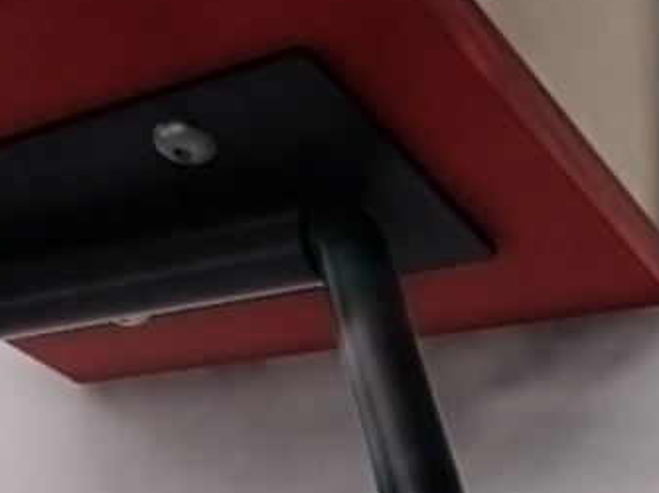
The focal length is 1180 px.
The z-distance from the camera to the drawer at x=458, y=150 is 13.8 centimetres.
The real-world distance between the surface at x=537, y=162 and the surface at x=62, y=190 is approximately 6.3 centimetres.
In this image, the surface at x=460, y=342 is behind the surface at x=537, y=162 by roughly 4.3 centimetres.
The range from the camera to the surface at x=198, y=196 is 15.3 centimetres.
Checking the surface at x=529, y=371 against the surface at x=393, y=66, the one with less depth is the surface at x=393, y=66.
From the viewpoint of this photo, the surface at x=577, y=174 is 14.2 centimetres away.
